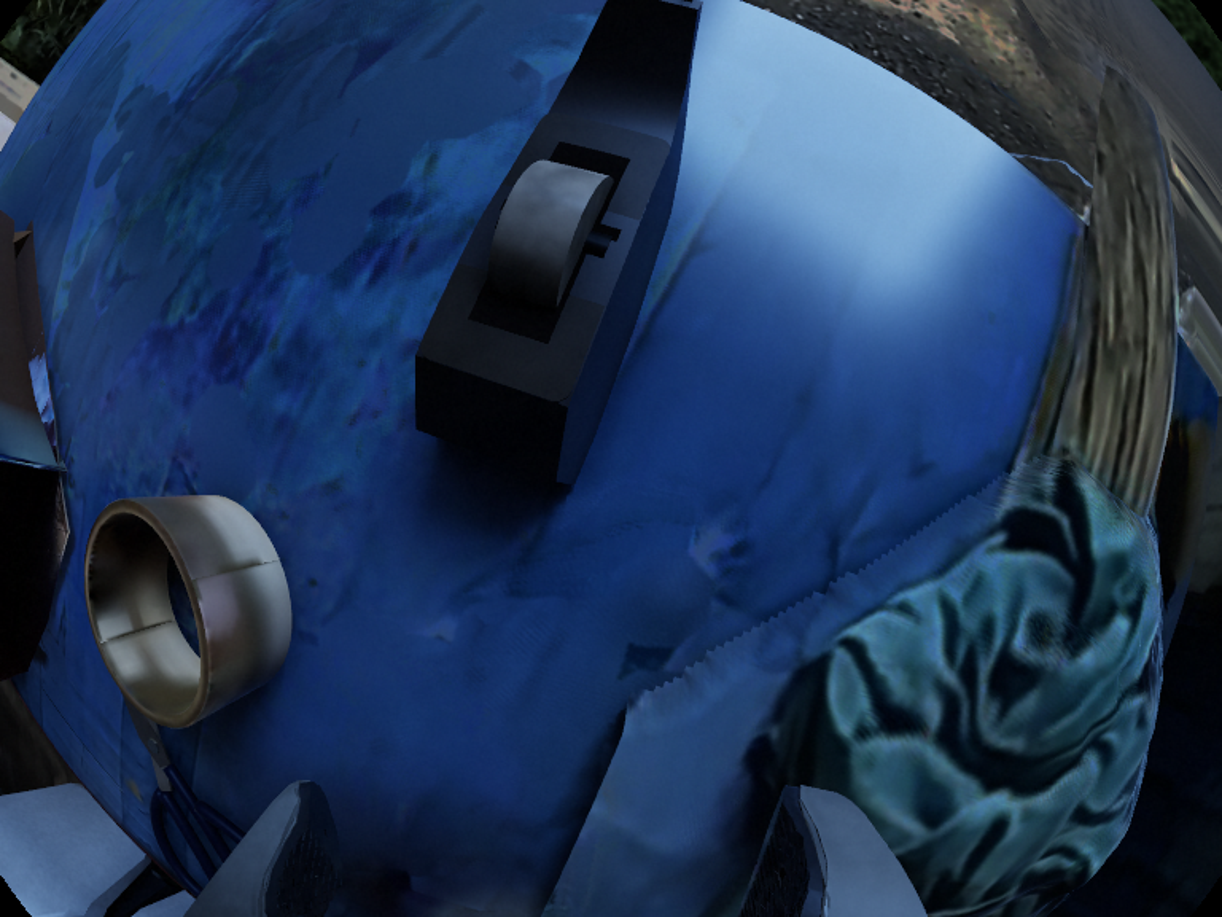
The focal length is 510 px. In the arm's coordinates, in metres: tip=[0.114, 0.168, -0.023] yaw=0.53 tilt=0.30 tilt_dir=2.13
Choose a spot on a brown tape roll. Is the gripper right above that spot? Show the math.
Brown tape roll: at (136, 621)
Going straight down, the gripper lands at: (569, 679)
Gap right in the picture ≈ -0.186 m
Gap up in the picture ≈ 0.005 m
Picture right, in the arm's axes = (cos(yaw), sin(yaw)) = (cos(0.53), sin(0.53)) = (0.863, 0.506)
Picture up, in the arm's axes = (-sin(yaw), cos(yaw)) = (-0.506, 0.863)
Move = gap right × picture right + gap up × picture up = -0.186 × (0.863, 0.506) + 0.005 × (-0.506, 0.863) = (-0.163, -0.090) m
Target = tip + move = (0.114, 0.168) + (-0.163, -0.090) = (-0.049, 0.078) m
Distance to move = √((-0.163)² + (-0.090)²) = 0.186 m
Lined up (within 0.02 m)? 0.186 ≥ 0.02, so no
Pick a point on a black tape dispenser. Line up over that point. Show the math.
Black tape dispenser: at (564, 201)
Going straight down, the gripper lands at: (569, 679)
Gap right in the picture ≈ 0.003 m
Gap up in the picture ≈ 0.134 m
Picture right, in the arm's axes = (cos(yaw), sin(yaw)) = (cos(0.53), sin(0.53)) = (0.863, 0.506)
Picture up, in the arm's axes = (-sin(yaw), cos(yaw)) = (-0.506, 0.863)
Move = gap right × picture right + gap up × picture up = 0.003 × (0.863, 0.506) + 0.134 × (-0.506, 0.863) = (-0.065, 0.117) m
Target = tip + move = (0.114, 0.168) + (-0.065, 0.117) = (0.049, 0.285) m
Distance to move = √((-0.065)² + 0.117²) = 0.134 m
Already lined up (within 0.02 m)? 0.134 ≥ 0.02, so no
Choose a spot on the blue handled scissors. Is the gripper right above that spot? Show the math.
Blue handled scissors: at (175, 779)
Going straight down, the gripper lands at: (569, 679)
Gap right in the picture ≈ -0.206 m
Gap up in the picture ≈ -0.088 m
Picture right, in the arm's axes = (cos(yaw), sin(yaw)) = (cos(0.53), sin(0.53)) = (0.863, 0.506)
Picture up, in the arm's axes = (-sin(yaw), cos(yaw)) = (-0.506, 0.863)
Move = gap right × picture right + gap up × picture up = -0.206 × (0.863, 0.506) + (-0.088) × (-0.506, 0.863) = (-0.133, -0.180) m
Target = tip + move = (0.114, 0.168) + (-0.133, -0.180) = (-0.019, -0.012) m
Distance to move = √((-0.133)² + (-0.180)²) = 0.224 m
Lined up (within 0.02 m)? 0.224 ≥ 0.02, so no
